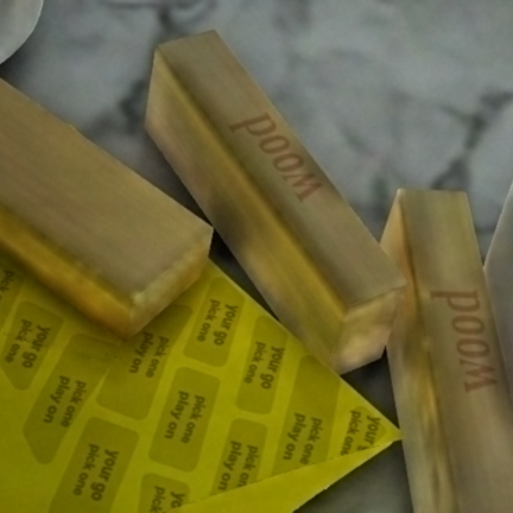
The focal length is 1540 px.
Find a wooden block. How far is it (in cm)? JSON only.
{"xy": [52, 183], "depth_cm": 30.2}
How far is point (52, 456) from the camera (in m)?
0.278
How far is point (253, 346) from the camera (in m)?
0.304
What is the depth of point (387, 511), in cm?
29.2
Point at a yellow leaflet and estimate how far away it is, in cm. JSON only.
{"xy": [277, 488], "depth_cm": 28.2}
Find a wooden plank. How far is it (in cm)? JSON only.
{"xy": [194, 83], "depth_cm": 31.7}
